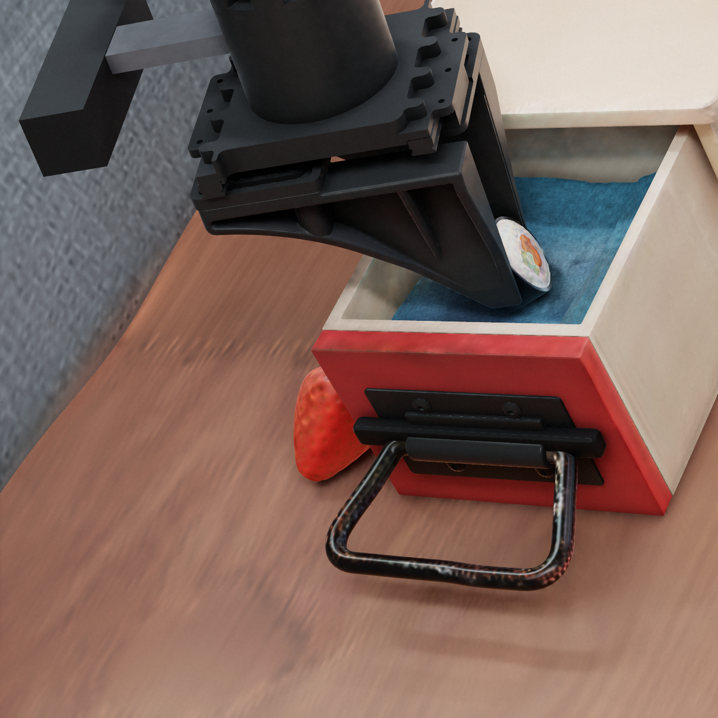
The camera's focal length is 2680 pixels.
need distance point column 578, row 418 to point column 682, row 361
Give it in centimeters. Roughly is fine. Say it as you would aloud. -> six centimetres
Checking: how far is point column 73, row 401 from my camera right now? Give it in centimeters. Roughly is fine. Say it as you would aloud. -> one hundred twenty centimetres
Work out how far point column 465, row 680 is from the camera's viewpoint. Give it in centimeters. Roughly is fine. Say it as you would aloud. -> ninety-nine centimetres
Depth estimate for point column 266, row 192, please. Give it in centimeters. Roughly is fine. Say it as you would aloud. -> ninety-six centimetres
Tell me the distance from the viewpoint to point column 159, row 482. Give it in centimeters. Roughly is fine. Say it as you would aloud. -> one hundred fourteen centimetres
